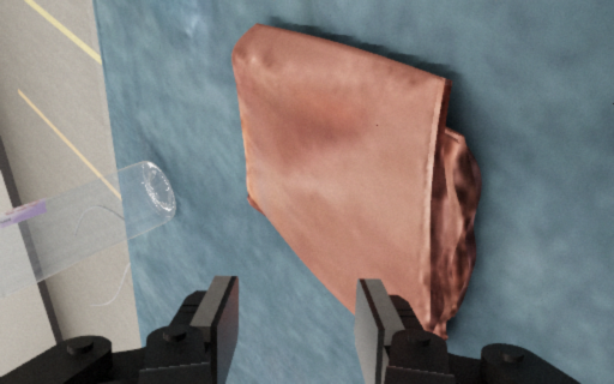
Which one is less deep in the scene, the point at (511, 112) or the point at (354, 352)?
point at (511, 112)
Now find how far the point at (128, 144) is from the folded reddish-brown cloth located at (347, 198). Measure in cm. A rough figure will do. Digits only.
29
Which is closer to the camera if you compare the point at (359, 203) and the clear plastic bottle located at (40, 240)?
point at (359, 203)
Please give distance of the clear plastic bottle located at (40, 240) from the point at (354, 352). Measure in cm. A rough figure will do. Digits only.
23
